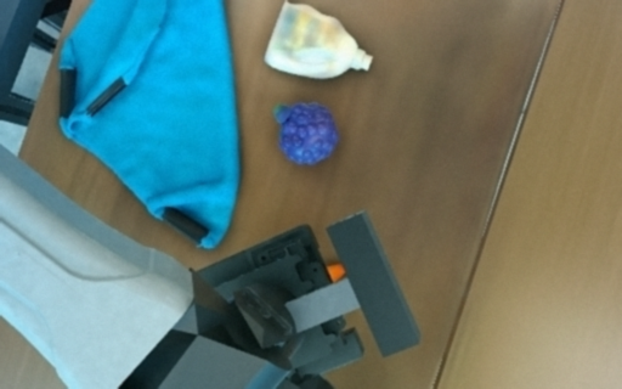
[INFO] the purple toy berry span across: 5.3cm
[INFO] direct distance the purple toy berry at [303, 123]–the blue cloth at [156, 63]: 15.7cm
